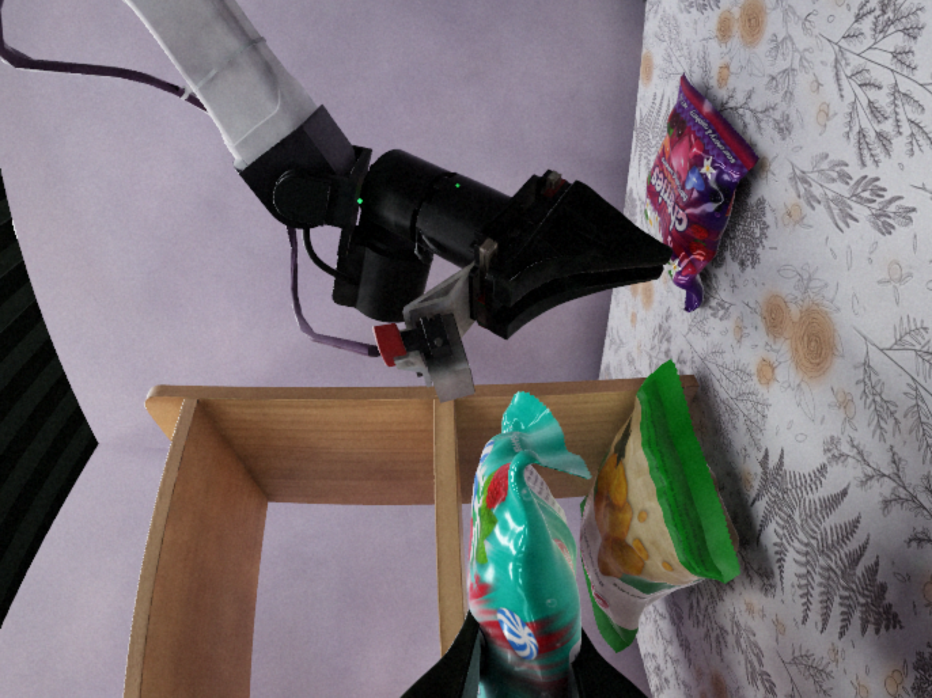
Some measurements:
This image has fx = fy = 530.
Operator: left/right distance from the fingertips to the purple candy bag at <703, 140>
A. 0.130 m to the right B. 0.130 m to the left
Robot: A.
Operator: Seen from my wrist camera, is the purple candy bag at <703, 140> above or below my line, and how far?
A. 0.231 m down B. 0.231 m up
Robot: B.
Operator: How far forward of the tool tip is the purple candy bag at <703, 140>, along the tool axis?
A. 0.346 m B. 0.201 m
Robot: B.
